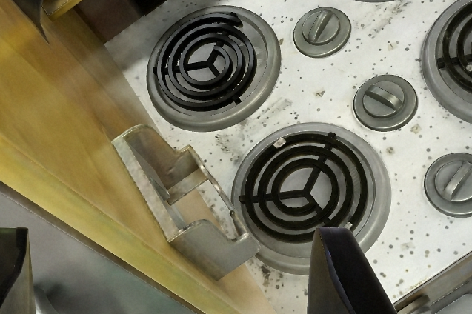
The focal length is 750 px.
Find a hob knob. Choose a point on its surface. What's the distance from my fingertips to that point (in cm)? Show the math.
Where the fingertips would meet: pixel (172, 257), depth ≈ 14.6 cm
Hob knob: pixel (382, 99), depth ≈ 63.3 cm
Forward = object depth − fingertip depth = 63.3 − 14.6 = 48.7 cm
Right of the fingertips ≈ 18.8 cm
Down from the fingertips ≈ -5.3 cm
Straight-line distance = √(forward² + right² + down²) = √(48.7² + 18.8² + (-5.3)²) = 52.5 cm
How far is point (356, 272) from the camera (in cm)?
12.2
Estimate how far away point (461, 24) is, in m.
0.646
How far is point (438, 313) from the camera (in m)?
0.686
